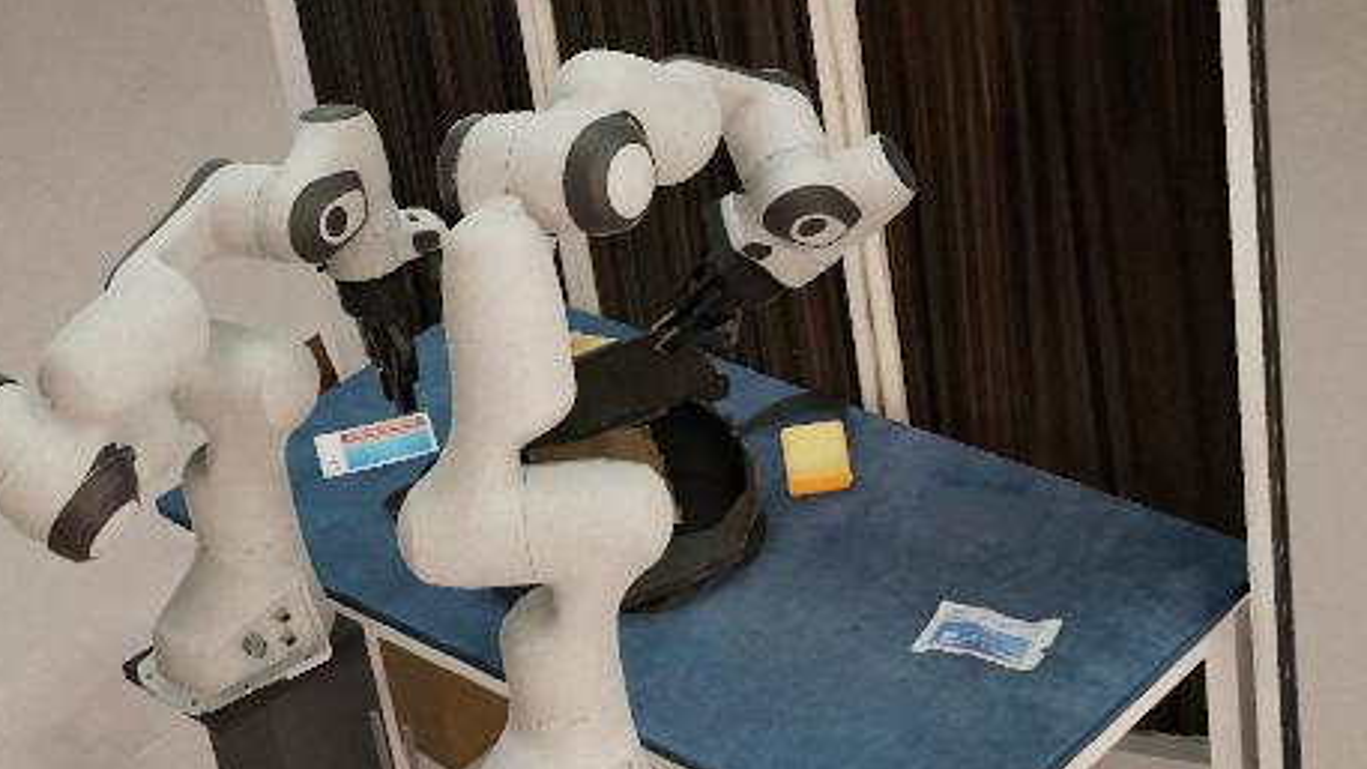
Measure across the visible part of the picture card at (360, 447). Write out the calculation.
Real size ≈ 13.7 cm
Opposite edges: (320, 457), (433, 432)
Size in pixels = √((433 − 320)² + (457 − 432)²) = 116 px
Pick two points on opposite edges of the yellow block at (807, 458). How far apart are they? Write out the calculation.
Real size ≈ 7.1 cm
Opposite edges: (784, 462), (846, 453)
Size in pixels = √((846 − 784)² + (462 − 453)²) = 63 px
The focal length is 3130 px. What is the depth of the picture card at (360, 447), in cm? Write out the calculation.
Depth = focal length × real size / size in pixels = 3130 × 13.7 / 116 = 369.7 cm
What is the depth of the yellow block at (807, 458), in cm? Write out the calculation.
Depth = focal length × real size / size in pixels = 3130 × 7.1 / 63 = 352.7 cm
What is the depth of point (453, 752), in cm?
431.5
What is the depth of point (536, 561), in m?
2.859
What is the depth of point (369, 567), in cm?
350.6
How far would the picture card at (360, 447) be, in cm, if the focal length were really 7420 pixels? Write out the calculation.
Depth = focal length × real size / size in pixels = 7420 × 13.7 / 116 = 876.3 cm
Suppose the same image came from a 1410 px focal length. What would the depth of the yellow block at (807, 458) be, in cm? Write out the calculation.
Depth = focal length × real size / size in pixels = 1410 × 7.1 / 63 = 158.9 cm
